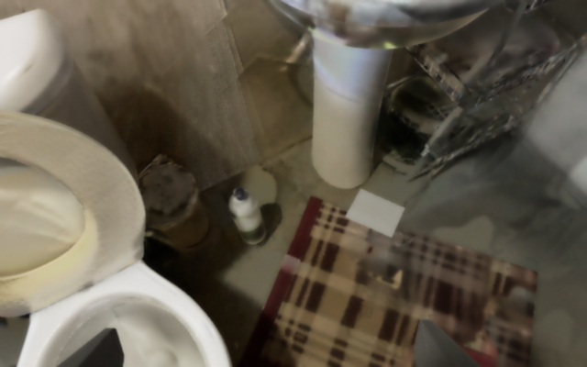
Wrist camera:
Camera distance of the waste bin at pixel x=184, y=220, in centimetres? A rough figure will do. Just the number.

103

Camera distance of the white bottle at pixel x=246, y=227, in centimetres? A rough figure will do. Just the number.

109

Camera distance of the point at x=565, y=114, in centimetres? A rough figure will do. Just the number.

115

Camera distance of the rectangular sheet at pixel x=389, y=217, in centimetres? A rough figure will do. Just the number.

124

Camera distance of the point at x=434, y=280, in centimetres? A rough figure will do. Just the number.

114

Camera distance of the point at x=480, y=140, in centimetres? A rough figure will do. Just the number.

126

